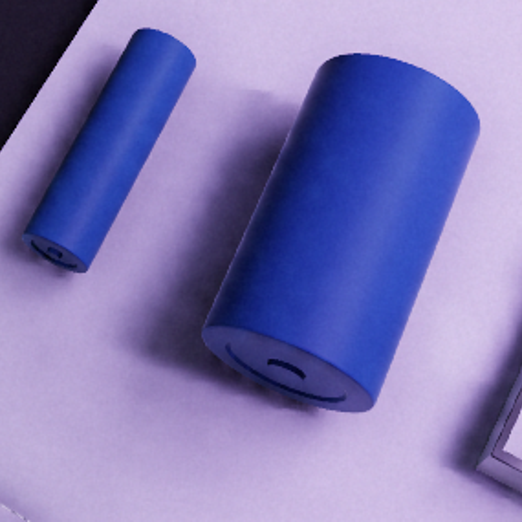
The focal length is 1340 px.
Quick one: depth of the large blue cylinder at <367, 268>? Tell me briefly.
9.0 inches or so.
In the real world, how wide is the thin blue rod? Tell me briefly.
0.6 inches wide.
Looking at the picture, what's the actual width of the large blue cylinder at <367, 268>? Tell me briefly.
1.3 inches wide.
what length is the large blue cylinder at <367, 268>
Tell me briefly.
I'd say 2.5 inches.
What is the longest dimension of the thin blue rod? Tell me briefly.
It comes to about 2.0 inches.
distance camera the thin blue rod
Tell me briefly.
It's 10.2 inches away.
